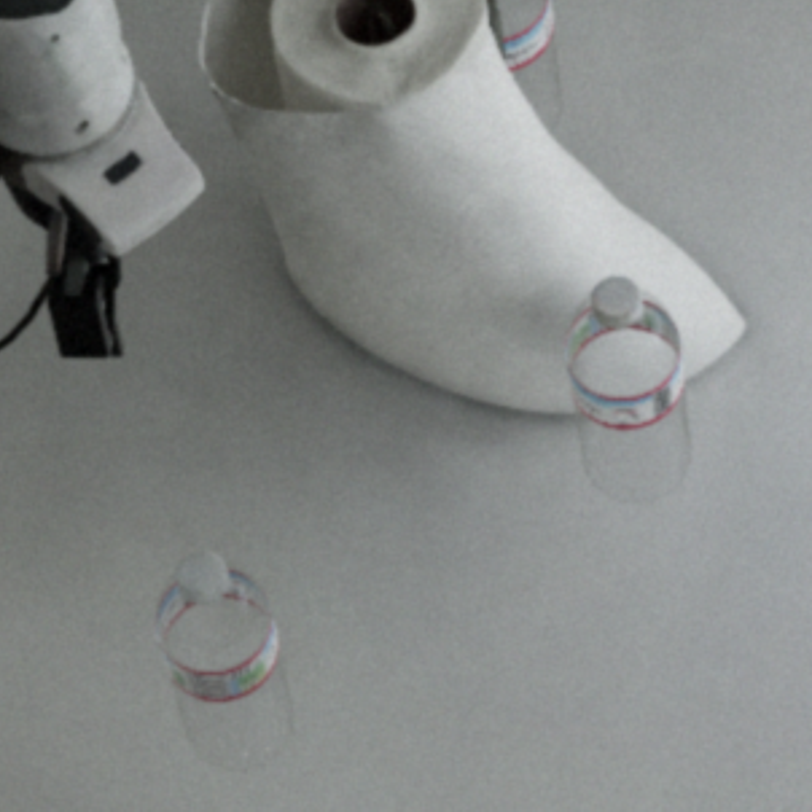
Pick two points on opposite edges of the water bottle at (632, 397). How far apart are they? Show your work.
Physical size ≈ 6.2 cm
Endpoints: (575, 403), (685, 392)
Apparent size = √((685 − 575)² + (403 − 392)²) = 111 px
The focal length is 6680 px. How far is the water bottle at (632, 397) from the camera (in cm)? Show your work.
Depth = focal length × physical size / apparent size = 6680 × 6.2 / 111 = 373.1 cm
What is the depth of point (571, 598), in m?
3.81
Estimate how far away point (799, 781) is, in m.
3.73
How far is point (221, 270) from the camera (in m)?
3.95
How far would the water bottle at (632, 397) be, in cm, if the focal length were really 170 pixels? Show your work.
Depth = focal length × physical size / apparent size = 170 × 6.2 / 111 = 9.5 cm
